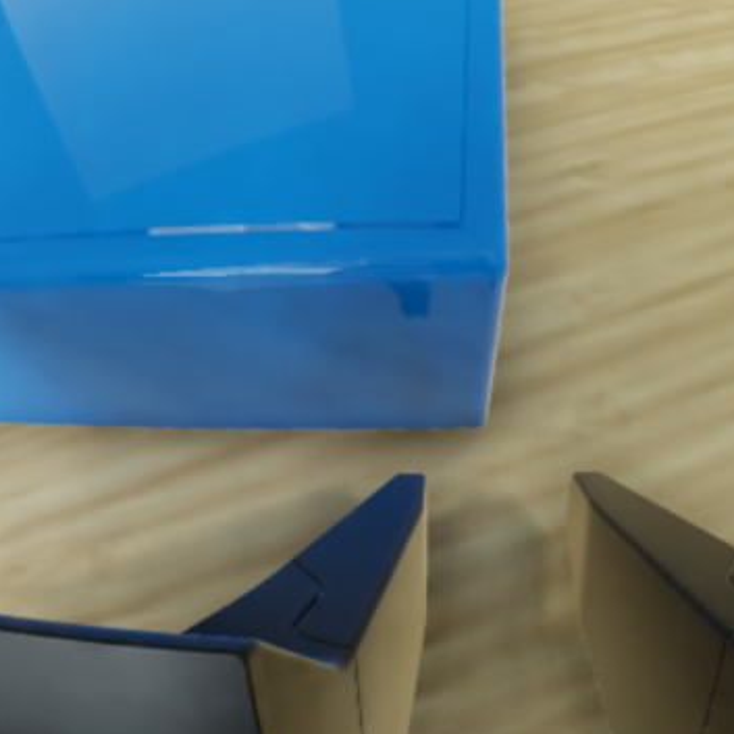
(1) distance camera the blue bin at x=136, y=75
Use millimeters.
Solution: 109 millimetres
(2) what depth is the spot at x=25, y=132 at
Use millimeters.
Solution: 106 millimetres
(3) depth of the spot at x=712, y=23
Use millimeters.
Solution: 171 millimetres
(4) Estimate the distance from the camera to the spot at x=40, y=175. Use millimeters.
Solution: 101 millimetres
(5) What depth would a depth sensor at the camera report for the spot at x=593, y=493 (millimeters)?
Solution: 94 millimetres
